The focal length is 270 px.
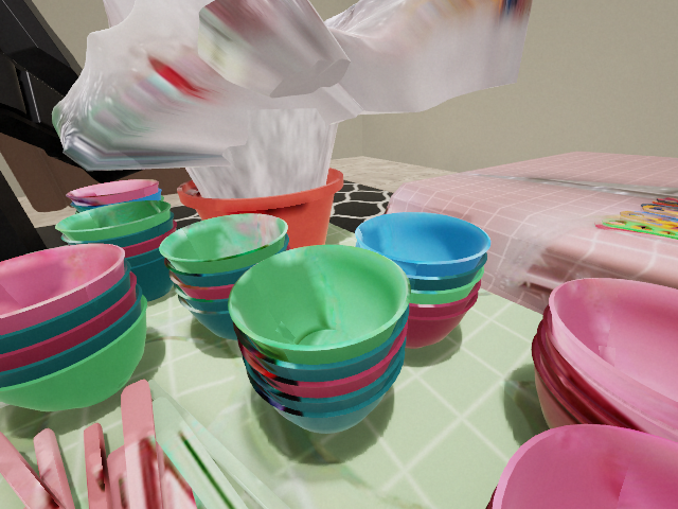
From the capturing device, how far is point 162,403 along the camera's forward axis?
5.57 inches

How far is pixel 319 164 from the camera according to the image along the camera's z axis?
10.19 inches

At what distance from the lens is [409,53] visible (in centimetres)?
22.9

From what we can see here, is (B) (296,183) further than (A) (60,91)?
No

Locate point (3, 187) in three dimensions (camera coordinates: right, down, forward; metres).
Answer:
(-0.734, -0.147, 0.585)

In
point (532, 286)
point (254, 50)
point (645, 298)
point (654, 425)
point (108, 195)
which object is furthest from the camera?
point (532, 286)

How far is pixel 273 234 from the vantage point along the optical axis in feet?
0.65

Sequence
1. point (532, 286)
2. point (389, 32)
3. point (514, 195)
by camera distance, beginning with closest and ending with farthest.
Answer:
1. point (389, 32)
2. point (532, 286)
3. point (514, 195)

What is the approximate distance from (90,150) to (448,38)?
28.3 cm

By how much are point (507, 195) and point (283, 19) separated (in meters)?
0.49

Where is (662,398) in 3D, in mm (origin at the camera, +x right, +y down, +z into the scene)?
(89, 40, 74)

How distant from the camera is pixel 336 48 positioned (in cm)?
18.2

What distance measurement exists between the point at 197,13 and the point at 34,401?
0.23m

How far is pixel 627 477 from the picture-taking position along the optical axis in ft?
0.22

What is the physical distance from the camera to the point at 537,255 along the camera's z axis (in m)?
0.37

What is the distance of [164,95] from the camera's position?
165mm

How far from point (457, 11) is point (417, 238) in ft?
0.61

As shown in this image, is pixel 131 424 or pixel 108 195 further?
pixel 108 195

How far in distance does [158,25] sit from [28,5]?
20.32 inches

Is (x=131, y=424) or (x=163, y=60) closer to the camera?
(x=131, y=424)

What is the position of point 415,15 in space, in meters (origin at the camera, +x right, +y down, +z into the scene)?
(0.061, -0.190, 0.213)

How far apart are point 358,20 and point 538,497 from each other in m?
0.35

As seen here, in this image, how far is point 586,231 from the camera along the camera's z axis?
13.51 inches
